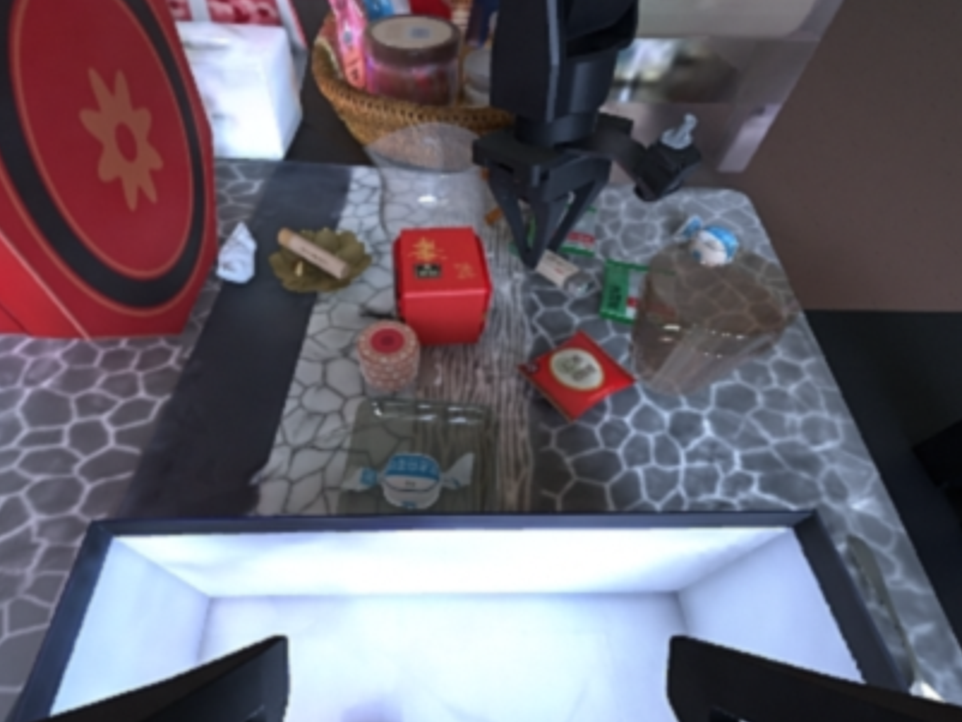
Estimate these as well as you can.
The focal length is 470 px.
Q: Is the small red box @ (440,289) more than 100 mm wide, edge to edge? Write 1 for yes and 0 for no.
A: 0
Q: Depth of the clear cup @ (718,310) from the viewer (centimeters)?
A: 34.7 cm
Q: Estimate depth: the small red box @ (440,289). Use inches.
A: 13.4 in
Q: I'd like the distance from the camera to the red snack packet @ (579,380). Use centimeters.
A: 34.9 cm
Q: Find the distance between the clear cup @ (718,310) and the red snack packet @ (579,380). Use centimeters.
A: 11.4 cm
